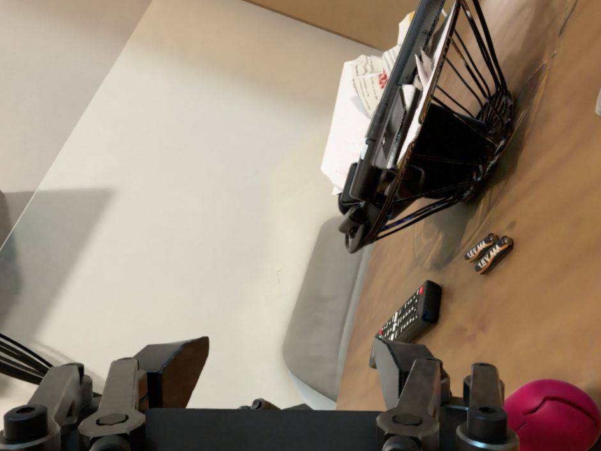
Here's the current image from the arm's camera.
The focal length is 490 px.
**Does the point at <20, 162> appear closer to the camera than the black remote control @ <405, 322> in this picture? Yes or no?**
No

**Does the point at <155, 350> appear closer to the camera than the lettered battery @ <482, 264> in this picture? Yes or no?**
Yes

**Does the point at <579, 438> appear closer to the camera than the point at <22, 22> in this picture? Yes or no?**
Yes

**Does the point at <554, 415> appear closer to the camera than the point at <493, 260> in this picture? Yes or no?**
Yes

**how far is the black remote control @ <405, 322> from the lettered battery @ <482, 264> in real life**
Approximately 14.5 cm

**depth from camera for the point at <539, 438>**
Approximately 21.3 cm

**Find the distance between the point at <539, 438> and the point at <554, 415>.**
Approximately 1.4 cm

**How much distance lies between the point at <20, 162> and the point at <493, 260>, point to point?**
Approximately 104.9 cm

